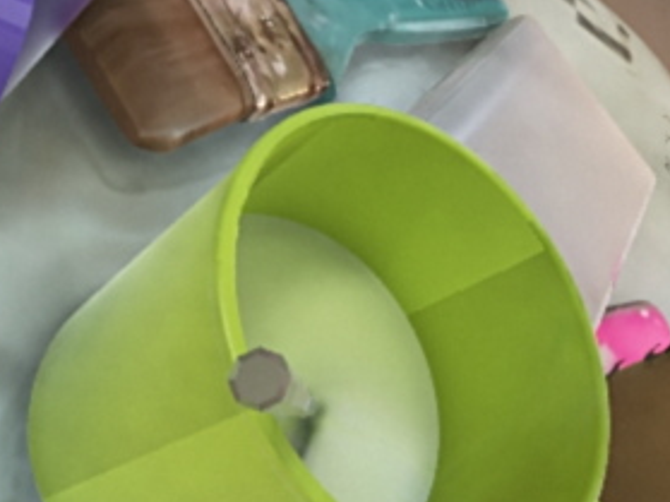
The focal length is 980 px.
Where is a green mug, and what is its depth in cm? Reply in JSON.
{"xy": [140, 428], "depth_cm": 15.6}
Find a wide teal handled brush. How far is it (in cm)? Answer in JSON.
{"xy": [205, 70], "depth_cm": 26.0}
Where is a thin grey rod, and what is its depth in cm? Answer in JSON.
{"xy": [253, 373], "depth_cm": 7.6}
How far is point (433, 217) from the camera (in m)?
0.207
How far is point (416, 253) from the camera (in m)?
0.215
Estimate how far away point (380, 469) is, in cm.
19.6
